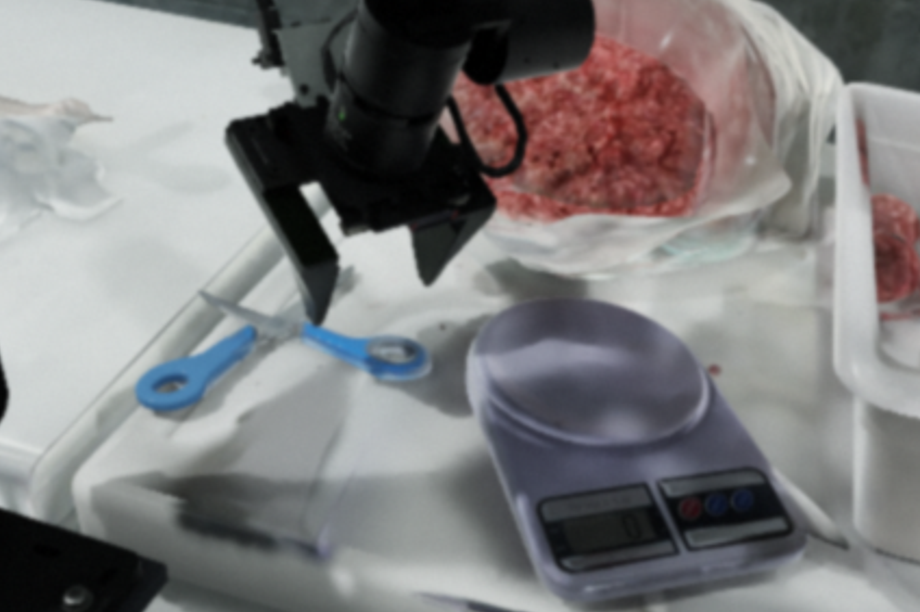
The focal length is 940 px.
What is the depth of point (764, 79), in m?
0.83
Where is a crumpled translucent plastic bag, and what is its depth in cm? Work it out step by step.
Pixel: (24, 183)
Edges: (8, 117), (37, 220)
Span in pixels = sqrt((37 - 8)^2 + (220 - 117)^2) = 107 px
True span: about 8.5 cm
Depth = focal length * true span / span in pixels = 940 * 8.5 / 107 = 74.7 cm
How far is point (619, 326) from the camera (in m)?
0.62
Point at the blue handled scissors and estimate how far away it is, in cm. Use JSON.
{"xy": [196, 372], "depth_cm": 57.4}
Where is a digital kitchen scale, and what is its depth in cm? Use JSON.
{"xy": [615, 489], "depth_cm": 52.0}
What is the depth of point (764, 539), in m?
0.51
